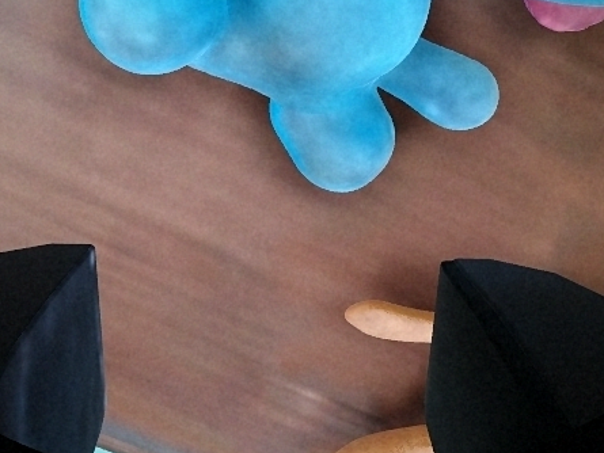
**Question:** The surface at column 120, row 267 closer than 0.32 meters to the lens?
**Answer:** yes

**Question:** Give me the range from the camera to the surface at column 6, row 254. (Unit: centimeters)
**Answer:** 7.6 centimeters

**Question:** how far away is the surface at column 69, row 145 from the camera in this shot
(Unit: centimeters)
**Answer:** 13.2 centimeters

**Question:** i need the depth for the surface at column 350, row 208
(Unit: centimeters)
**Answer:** 13.8 centimeters

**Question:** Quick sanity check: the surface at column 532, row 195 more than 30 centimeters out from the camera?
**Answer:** no

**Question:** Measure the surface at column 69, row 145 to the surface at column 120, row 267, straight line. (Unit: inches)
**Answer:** 1.0 inches

